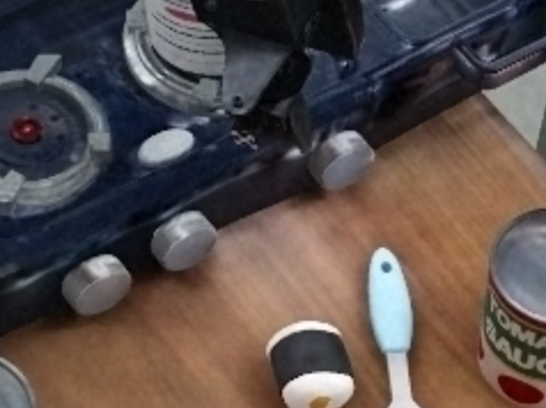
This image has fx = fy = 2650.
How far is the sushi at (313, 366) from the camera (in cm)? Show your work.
Actual size ≈ 3.4 cm
Endpoints: (275, 380), (348, 355)
Size in the image = √((348 − 275)² + (380 − 355)²) = 77 px
Distance from the camera = focal length × actual size ÷ size in the image = 2650 × 3.4 ÷ 77 = 117.0 cm
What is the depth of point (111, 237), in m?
1.177
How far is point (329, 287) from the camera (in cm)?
122.7
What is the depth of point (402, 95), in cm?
125.2
